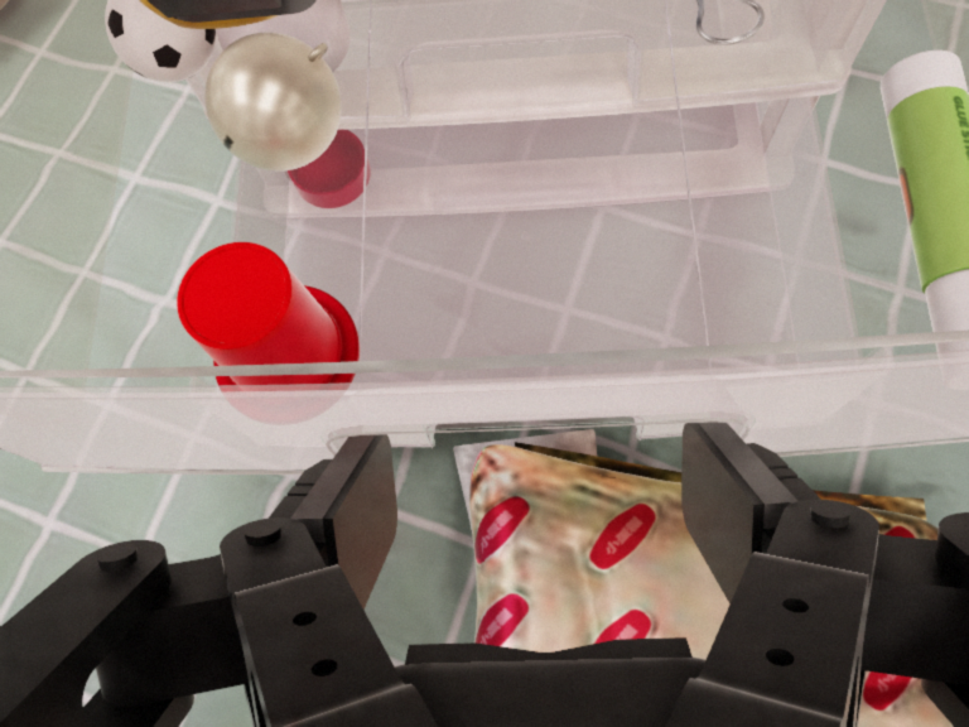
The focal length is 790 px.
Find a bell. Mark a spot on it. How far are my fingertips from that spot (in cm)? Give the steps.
Where the fingertips would meet: at (536, 475), depth ~ 15.4 cm
Bell: at (249, 101), depth ~ 16.1 cm
Forward = object depth - fingertip depth = 16.1 - 15.4 = 0.7 cm
Right of the fingertips ~ -5.8 cm
Down from the fingertips ~ -7.5 cm
Straight-line distance = sqrt(forward**2 + right**2 + down**2) = sqrt(0.7**2 + (-5.8)**2 + (-7.5)**2) = 9.5 cm
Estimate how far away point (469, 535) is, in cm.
28.7
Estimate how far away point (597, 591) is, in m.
0.226
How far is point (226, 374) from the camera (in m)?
0.114
